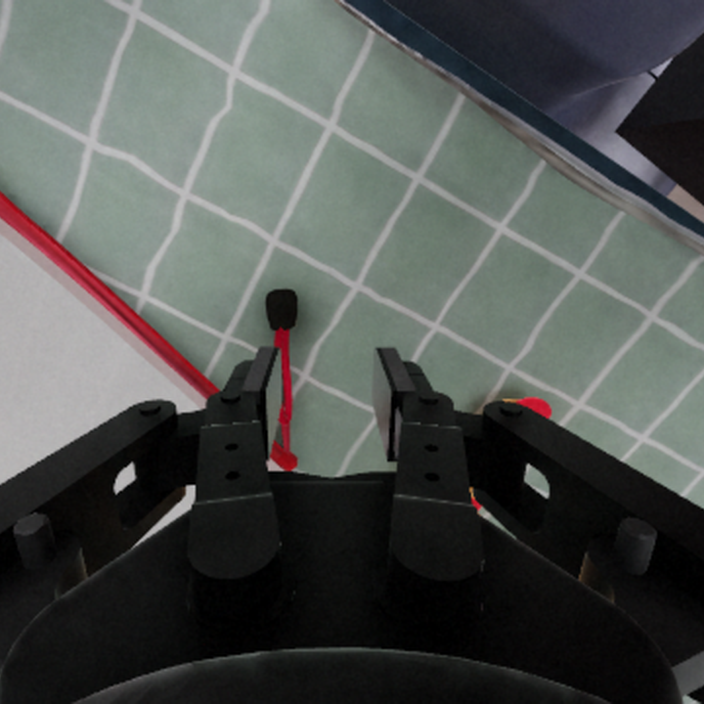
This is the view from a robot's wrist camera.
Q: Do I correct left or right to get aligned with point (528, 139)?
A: right
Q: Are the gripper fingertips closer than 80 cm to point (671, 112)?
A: yes
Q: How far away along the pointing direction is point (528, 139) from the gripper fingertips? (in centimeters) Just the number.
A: 5
